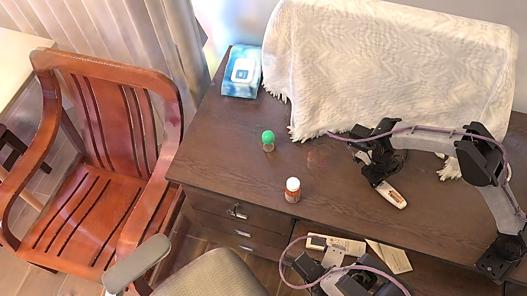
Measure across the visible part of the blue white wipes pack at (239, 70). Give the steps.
Physical span ≈ 13.1 cm
Opposite edges: (225, 68), (260, 73)
Span in the image = √((260 − 225)² + (73 − 68)²) = 35 px
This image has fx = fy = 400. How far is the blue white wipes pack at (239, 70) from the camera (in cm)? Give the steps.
Depth = focal length × physical span / span in the image = 400 × 13.1 / 35 = 149.7 cm
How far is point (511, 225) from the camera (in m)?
1.018
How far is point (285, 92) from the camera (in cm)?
142.7
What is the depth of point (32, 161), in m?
1.608
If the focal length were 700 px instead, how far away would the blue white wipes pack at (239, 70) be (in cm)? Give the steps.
Depth = focal length × physical span / span in the image = 700 × 13.1 / 35 = 262.0 cm
